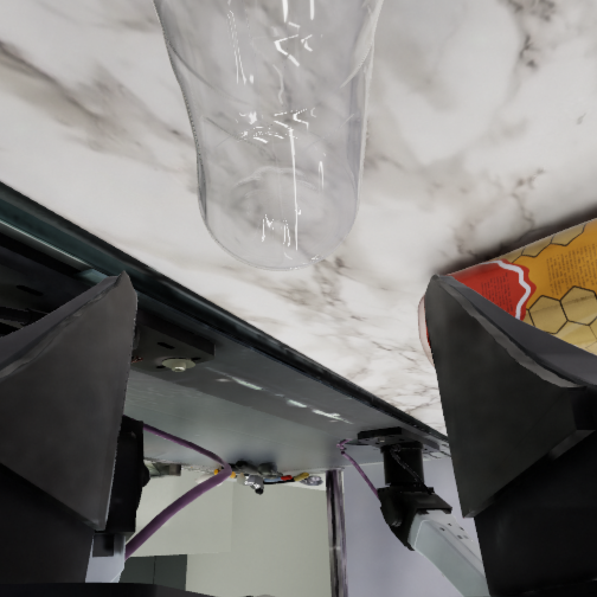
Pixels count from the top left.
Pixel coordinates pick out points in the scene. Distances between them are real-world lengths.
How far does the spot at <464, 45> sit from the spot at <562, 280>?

Straight line: 134 mm.

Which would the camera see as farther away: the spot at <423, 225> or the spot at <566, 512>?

The spot at <423, 225> is further.

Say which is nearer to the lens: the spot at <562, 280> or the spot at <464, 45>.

That's the spot at <464, 45>.

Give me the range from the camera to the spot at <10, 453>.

I'd estimate 84 mm.

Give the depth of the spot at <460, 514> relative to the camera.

That's 1054 mm.

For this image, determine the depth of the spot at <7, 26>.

About 182 mm from the camera.

